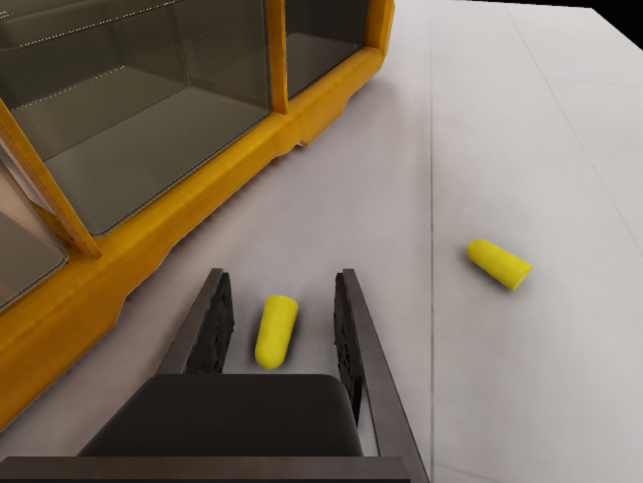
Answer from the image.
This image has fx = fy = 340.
- What distance separates point (385, 241) from the camera?
(a) 0.096 m
(b) 0.162 m
(c) 0.275 m
- b
- what depth is the yellow foam earplug at (267, 354) at
(a) 0.115 m
(b) 0.218 m
- a
- Please report the distance between the lens and point (220, 324).
(a) 0.106 m
(b) 0.201 m
(c) 0.379 m
(d) 0.717 m
- a
- Does point (319, 247) or point (628, 212) sit farther from the camera?
(a) point (319, 247)
(b) point (628, 212)
- b
- From point (220, 324), how far is the yellow foam earplug at (267, 354)?
- 0.020 m.
- Does point (618, 192) lie beyond 0.08 m of the camera?
(a) Yes
(b) No
- a
- Along the viewing direction, how far away is point (26, 444)?
(a) 0.102 m
(b) 0.376 m
(c) 0.722 m
(d) 0.196 m
- a
- Quick one: depth of point (335, 241)?
(a) 0.077 m
(b) 0.161 m
(c) 0.335 m
- b
